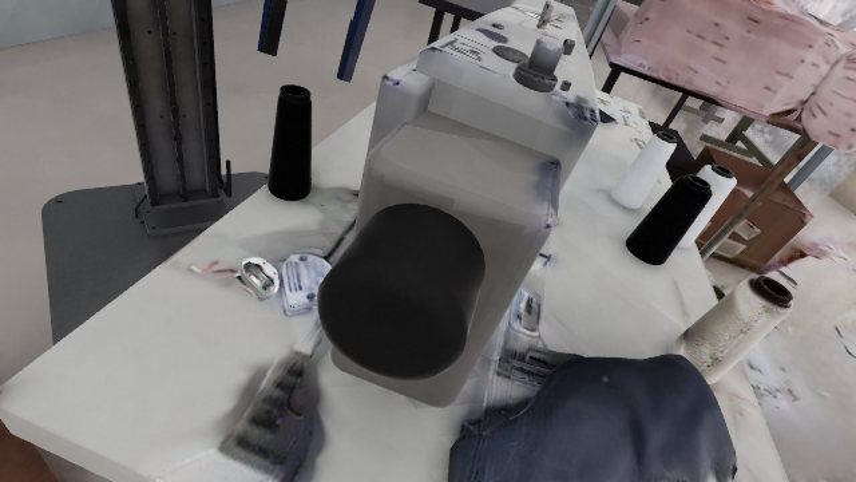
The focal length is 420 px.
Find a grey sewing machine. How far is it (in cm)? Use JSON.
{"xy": [440, 251], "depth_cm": 18.7}
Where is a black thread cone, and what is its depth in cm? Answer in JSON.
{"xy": [297, 142], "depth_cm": 41.4}
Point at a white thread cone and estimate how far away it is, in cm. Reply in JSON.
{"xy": [729, 336], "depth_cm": 36.9}
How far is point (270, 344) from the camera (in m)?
0.318
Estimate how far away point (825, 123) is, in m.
1.221
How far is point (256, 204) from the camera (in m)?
0.435
